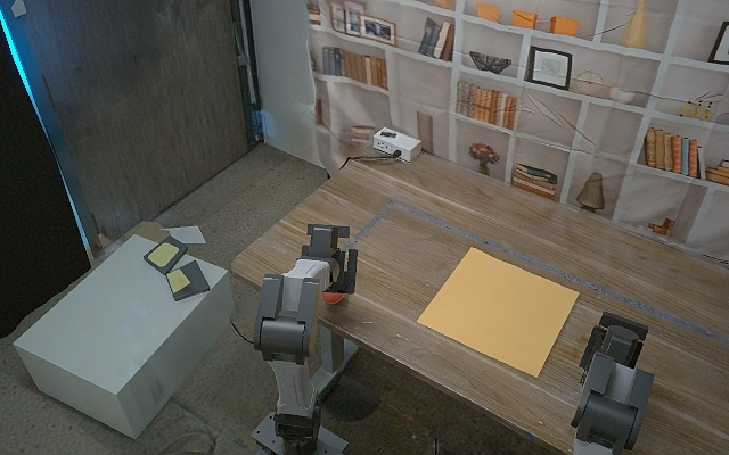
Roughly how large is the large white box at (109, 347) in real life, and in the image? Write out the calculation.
Real span ≈ 67.9 cm
Endpoints: (64, 403), (187, 254)
Span in pixels = sqrt((187 - 64)^2 + (403 - 254)^2) = 193 px
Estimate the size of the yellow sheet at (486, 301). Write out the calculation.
Real span ≈ 30.0 cm
Endpoints: (445, 282), (558, 336)
Span in pixels = sqrt((558 - 445)^2 + (336 - 282)^2) = 125 px
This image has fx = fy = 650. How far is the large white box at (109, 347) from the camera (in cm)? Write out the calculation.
Distance from the camera = focal length * real span / span in pixels = 650 * 67.9 / 193 = 228.7 cm
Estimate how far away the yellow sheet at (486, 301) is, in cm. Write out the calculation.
Distance from the camera = focal length * real span / span in pixels = 650 * 30.0 / 125 = 156.0 cm
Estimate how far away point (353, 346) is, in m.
2.544
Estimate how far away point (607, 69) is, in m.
1.589
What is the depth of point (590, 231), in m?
1.808
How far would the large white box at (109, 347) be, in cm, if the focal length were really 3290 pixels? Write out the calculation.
Distance from the camera = focal length * real span / span in pixels = 3290 * 67.9 / 193 = 1157.5 cm
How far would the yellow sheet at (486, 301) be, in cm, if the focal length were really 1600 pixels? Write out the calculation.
Distance from the camera = focal length * real span / span in pixels = 1600 * 30.0 / 125 = 384.0 cm
